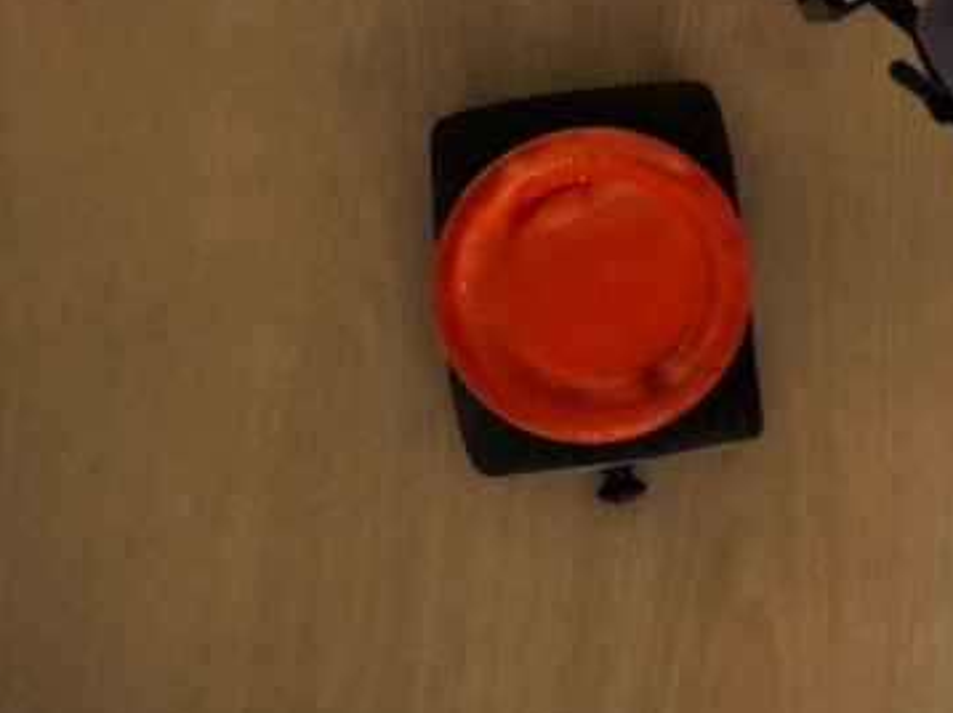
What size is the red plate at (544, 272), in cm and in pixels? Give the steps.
Actual span ≈ 14.2 cm
Edge pixels: (431, 284), (752, 284)
Span in pixels = 752 - 431 = 321 px
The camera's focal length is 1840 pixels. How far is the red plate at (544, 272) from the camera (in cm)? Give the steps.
Distance from the camera = focal length × actual span / span in pixels = 1840 × 14.2 / 321 = 81.4 cm
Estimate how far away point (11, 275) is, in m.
0.901
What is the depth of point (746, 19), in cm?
91.9
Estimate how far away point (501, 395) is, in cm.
81.2
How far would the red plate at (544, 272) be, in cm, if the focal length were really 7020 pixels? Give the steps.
Distance from the camera = focal length × actual span / span in pixels = 7020 × 14.2 / 321 = 310.5 cm
